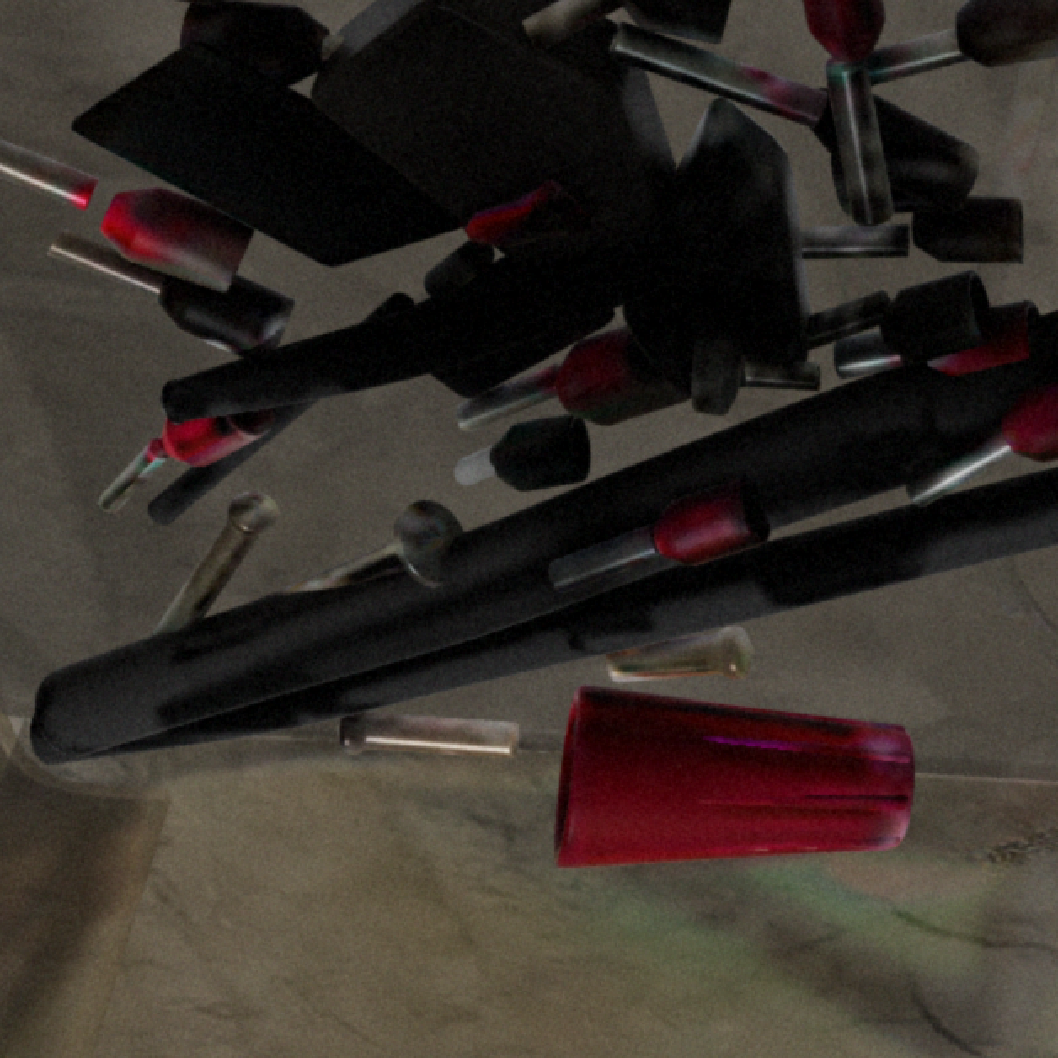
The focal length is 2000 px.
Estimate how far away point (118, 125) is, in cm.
11.4
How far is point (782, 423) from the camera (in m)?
0.127
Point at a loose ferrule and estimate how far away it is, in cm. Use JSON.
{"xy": [974, 238], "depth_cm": 11.5}
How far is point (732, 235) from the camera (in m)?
0.116
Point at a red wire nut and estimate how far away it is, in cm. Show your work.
Position in the image: (742, 767)
Edges: (559, 774), (909, 818)
Span in pixels = √((909 - 559)² + (818 - 774)²) = 353 px
Actual span ≈ 2.7 cm
Depth = focal length × actual span / span in pixels = 2000 × 2.7 / 353 = 15.3 cm
